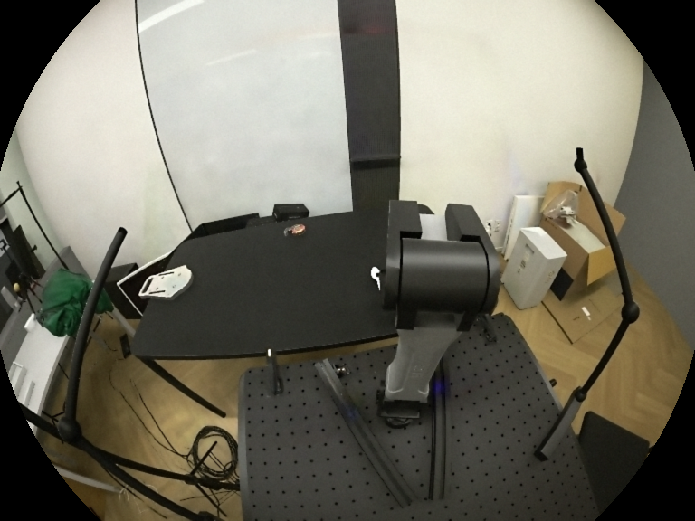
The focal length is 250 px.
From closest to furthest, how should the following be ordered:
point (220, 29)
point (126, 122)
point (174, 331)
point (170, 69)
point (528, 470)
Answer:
point (528, 470) < point (174, 331) < point (220, 29) < point (170, 69) < point (126, 122)

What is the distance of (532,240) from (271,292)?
1.59 m

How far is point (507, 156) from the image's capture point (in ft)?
4.71

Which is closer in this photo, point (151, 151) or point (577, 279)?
point (151, 151)

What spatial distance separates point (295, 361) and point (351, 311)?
86.6 cm

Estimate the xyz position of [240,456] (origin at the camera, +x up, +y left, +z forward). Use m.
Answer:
(-0.386, 0.211, 0.347)

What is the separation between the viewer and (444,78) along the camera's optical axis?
109.3 centimetres

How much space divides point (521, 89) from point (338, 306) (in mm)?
1817

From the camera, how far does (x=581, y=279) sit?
133.2cm

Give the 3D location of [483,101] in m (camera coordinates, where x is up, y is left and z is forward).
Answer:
(1.012, -0.868, 1.181)

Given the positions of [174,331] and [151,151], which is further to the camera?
[151,151]

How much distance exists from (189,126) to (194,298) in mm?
1053

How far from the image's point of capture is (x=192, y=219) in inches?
59.05

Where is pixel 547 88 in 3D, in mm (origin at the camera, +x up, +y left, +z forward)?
(1260, -1465, 1059)

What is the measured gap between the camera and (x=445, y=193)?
160.2cm

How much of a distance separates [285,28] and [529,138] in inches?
69.98

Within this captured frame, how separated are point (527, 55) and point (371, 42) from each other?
3.611 feet

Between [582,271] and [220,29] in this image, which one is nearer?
[220,29]

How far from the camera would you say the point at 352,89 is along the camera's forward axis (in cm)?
112.8

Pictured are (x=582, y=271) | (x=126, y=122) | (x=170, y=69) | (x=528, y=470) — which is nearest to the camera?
(x=528, y=470)

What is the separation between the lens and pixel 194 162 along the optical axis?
1.25 metres

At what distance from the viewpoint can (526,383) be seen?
0.40 metres

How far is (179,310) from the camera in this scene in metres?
0.74
